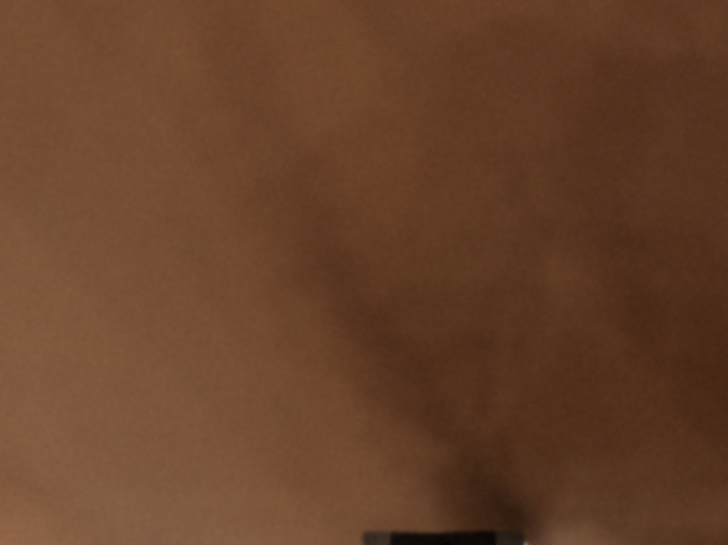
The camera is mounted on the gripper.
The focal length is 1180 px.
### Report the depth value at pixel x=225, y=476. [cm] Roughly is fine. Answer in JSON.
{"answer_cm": 28}

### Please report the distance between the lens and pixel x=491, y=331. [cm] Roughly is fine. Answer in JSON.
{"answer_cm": 18}

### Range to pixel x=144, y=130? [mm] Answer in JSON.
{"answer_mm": 211}

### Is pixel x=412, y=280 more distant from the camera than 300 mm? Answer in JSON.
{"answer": false}

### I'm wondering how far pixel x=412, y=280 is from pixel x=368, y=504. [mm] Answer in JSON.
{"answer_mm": 75}

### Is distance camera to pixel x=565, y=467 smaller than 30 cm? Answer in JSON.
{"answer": true}

